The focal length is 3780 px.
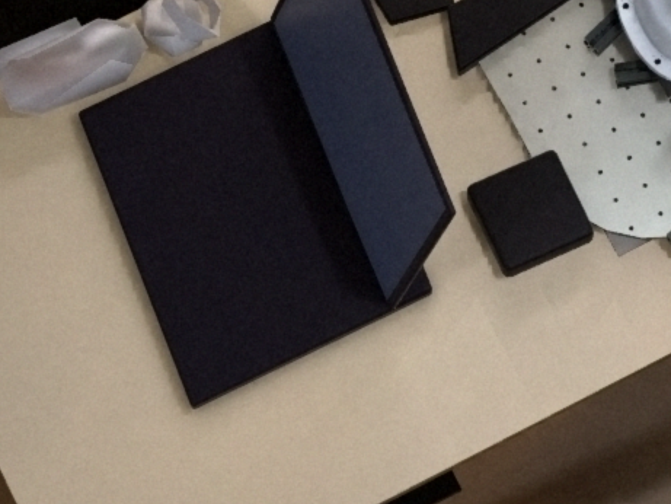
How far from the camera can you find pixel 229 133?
4620 millimetres

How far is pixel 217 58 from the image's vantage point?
464.6 cm

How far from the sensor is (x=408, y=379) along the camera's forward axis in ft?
14.949

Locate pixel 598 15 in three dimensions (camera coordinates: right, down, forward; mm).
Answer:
(324, -291, 4658)

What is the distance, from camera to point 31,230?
181.91 inches

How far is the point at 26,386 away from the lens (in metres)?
4.568

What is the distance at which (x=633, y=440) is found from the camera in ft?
17.314

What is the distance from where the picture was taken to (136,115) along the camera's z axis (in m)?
4.630

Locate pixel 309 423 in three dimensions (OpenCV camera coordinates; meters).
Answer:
(-0.031, 0.206, 4.546)

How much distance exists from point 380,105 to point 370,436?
41.2 centimetres

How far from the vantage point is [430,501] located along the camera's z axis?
5143mm

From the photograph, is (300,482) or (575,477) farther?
(575,477)

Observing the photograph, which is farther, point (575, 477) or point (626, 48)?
point (575, 477)

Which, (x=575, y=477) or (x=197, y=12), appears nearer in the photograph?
(x=197, y=12)

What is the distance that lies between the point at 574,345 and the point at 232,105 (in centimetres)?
51.1

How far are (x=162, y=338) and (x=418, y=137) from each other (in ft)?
1.494

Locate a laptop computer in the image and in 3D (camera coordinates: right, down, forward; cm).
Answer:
(299, 126), at (-4.4, -15.4, 462.0)

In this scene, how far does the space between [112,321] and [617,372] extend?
614mm
